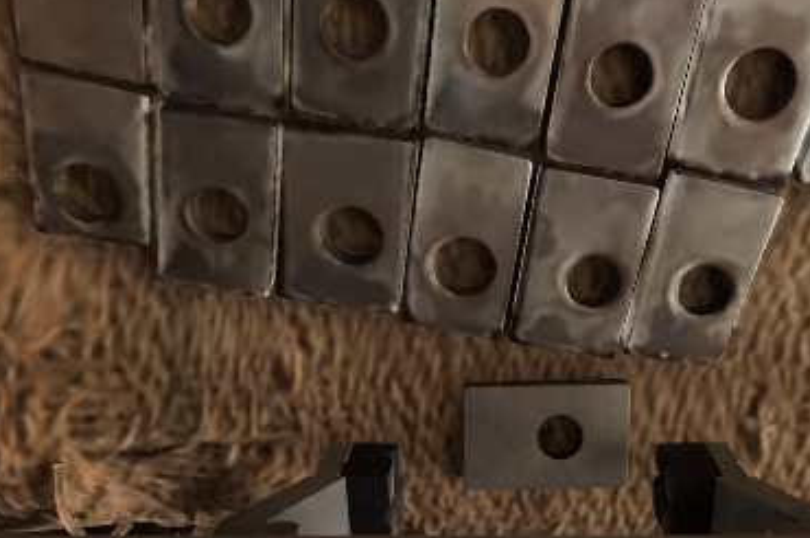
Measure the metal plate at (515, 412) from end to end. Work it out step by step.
Physical span ≈ 3.8 cm
Edge pixels: (462, 434), (628, 434)
Span in the image = 628 - 462 = 166 px
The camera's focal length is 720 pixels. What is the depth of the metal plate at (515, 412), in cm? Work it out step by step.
Distance = focal length × physical span / span in the image = 720 × 3.8 / 166 = 16.5 cm
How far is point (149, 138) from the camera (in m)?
0.14
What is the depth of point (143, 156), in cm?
14.0
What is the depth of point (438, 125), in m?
0.14
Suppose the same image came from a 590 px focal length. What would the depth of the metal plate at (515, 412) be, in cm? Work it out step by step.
Distance = focal length × physical span / span in the image = 590 × 3.8 / 166 = 13.5 cm
